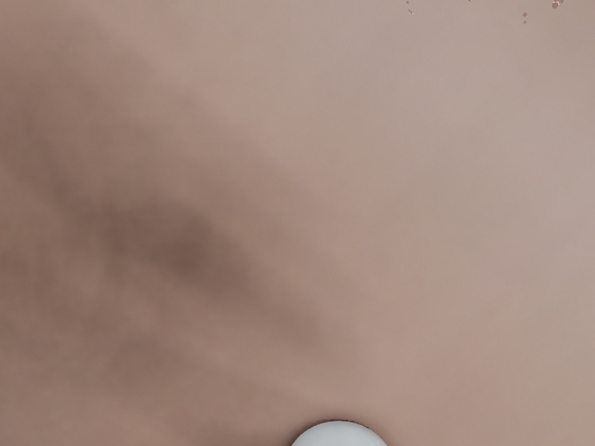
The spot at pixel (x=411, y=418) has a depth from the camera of 338 millimeters.
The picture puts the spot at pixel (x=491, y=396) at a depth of 332 millimeters.
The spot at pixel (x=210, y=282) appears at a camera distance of 327 millimeters.
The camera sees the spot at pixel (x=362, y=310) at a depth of 326 millimeters.
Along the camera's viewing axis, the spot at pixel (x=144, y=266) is 328 millimeters out.
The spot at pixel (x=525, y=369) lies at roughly 327 millimeters from the camera.
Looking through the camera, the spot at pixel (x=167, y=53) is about 303 millimeters away.
